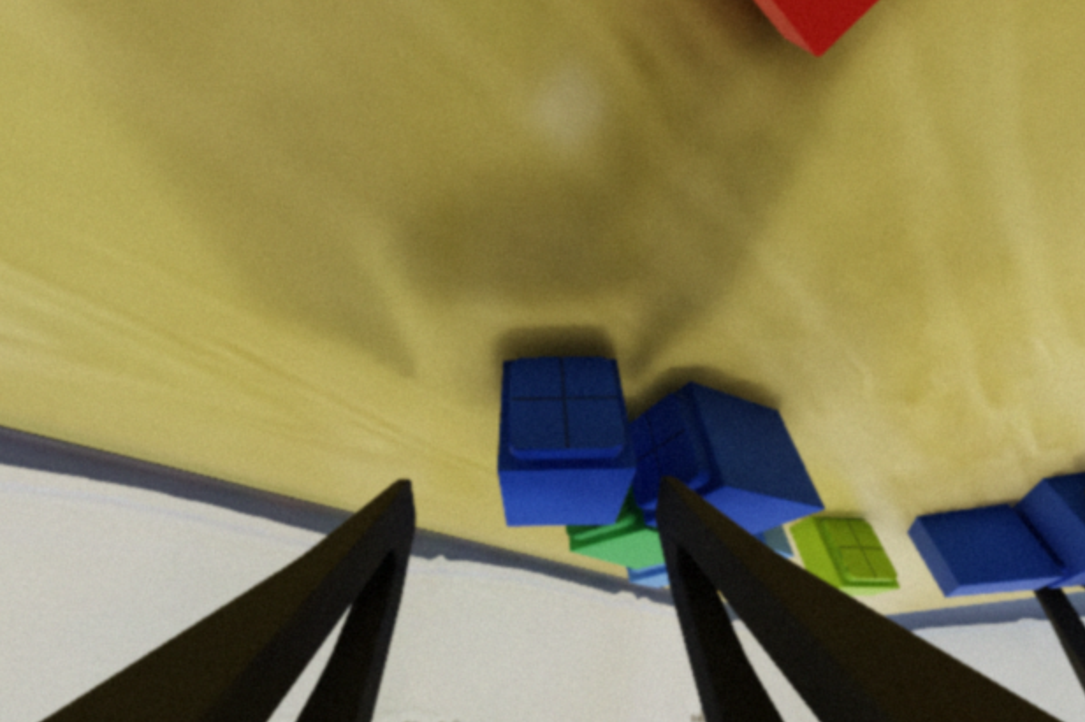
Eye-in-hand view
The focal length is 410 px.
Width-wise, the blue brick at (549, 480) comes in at 3.2cm.
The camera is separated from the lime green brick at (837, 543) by 20.1cm.
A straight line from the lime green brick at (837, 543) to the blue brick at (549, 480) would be 19.2cm long.
